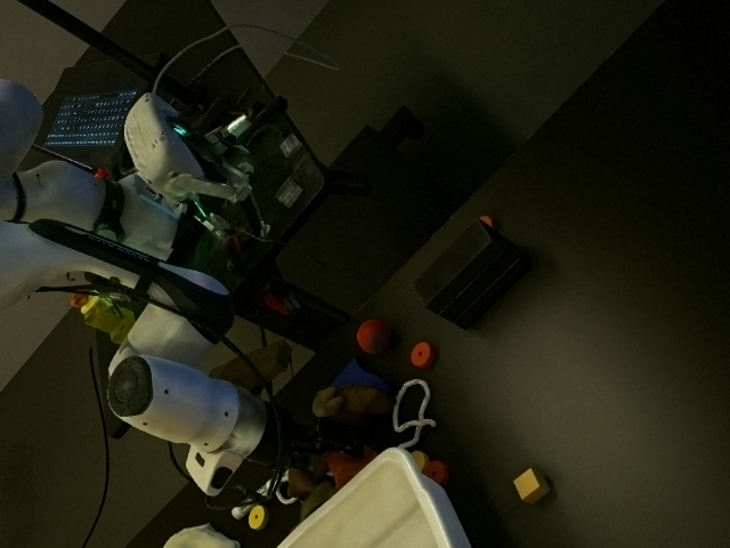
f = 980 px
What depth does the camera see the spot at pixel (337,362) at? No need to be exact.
5 feet, roughly.
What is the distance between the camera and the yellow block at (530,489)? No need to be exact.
4 feet or so.
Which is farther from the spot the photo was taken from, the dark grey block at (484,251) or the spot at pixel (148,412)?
The dark grey block at (484,251).
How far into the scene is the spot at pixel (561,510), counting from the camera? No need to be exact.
The camera is 4 feet from the spot at pixel (561,510).
